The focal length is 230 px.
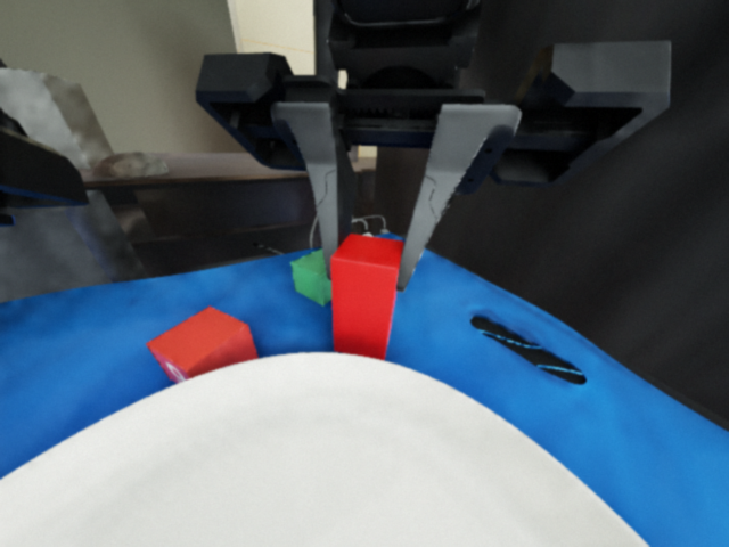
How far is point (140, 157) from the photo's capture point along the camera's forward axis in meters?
0.636

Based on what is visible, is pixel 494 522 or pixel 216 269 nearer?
pixel 494 522

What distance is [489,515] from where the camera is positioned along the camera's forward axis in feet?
0.248

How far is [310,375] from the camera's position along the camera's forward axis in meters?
0.101

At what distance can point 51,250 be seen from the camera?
1.128 ft

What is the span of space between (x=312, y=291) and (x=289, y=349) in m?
0.047

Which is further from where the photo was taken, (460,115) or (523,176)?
(523,176)

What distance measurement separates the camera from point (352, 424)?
9.7 centimetres

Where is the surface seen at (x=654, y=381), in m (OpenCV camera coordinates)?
(0.165, 0.061, 0.129)

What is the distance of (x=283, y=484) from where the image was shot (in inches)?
3.19

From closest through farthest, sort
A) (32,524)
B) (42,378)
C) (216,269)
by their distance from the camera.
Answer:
(32,524), (42,378), (216,269)

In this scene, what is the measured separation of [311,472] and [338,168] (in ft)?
0.411

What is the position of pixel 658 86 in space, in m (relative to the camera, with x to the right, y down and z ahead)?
(0.093, -0.059, 0.071)

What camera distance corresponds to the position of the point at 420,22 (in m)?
0.085

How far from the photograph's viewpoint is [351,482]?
0.082 meters

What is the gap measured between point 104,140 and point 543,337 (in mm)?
1351

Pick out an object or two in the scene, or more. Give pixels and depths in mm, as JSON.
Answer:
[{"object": "red block", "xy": [354, 309], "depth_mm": 107}]

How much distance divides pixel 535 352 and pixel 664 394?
57mm
